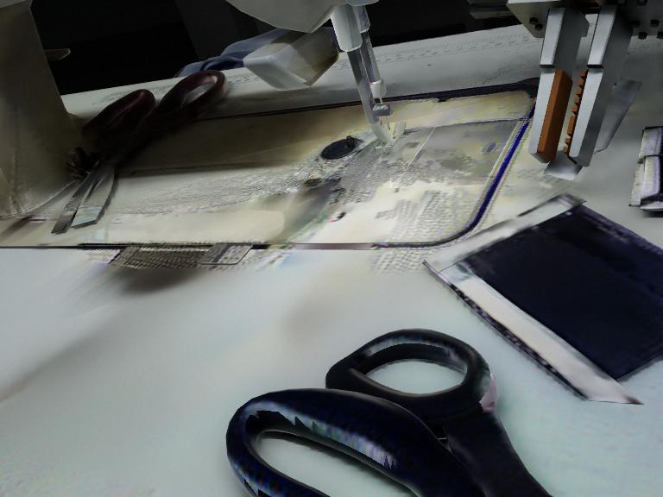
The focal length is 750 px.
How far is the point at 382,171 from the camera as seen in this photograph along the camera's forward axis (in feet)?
1.38

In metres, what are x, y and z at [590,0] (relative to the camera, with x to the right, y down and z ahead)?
(0.116, -0.111, 0.332)

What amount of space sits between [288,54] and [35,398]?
20.7cm

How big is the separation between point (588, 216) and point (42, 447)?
24.8 cm

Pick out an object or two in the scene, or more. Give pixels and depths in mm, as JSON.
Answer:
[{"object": "black scissors", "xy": [349, 423], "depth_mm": 242}, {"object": "sewing machine slide plate", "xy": [455, 147], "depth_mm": 419}]

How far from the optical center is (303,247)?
0.38 meters

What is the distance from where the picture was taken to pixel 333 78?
1.934 ft

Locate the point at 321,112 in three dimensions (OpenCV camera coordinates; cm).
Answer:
(-0.7, -9.7, 53.1)

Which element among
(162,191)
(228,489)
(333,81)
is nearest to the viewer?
(228,489)

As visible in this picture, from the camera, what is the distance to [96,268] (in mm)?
431

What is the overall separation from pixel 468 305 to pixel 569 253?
47mm

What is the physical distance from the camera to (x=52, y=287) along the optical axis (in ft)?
1.40

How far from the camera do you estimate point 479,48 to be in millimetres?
544

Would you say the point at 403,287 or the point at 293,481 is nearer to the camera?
the point at 293,481

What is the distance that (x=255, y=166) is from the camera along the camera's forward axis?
48.5cm

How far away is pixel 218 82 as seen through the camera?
63.1 centimetres

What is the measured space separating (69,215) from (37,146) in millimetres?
86

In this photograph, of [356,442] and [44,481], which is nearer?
[356,442]
